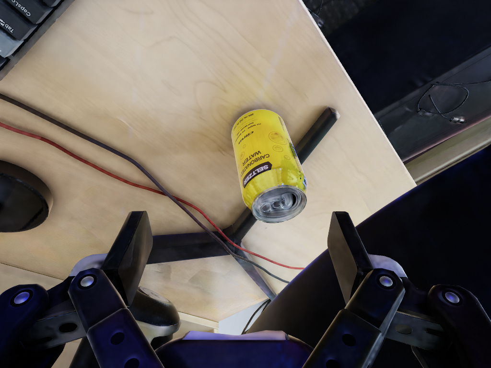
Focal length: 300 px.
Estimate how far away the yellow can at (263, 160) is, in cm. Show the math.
Actual span ≈ 12.7 cm
Edge pixels: (245, 114), (287, 220)
Span in pixels = √((287 − 245)² + (220 − 114)²) = 114 px
Distance = focal length × actual span ÷ span in pixels = 300 × 12.7 ÷ 114 = 33.4 cm
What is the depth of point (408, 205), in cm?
28.9
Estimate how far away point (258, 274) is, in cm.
60.9
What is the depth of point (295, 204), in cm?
29.8
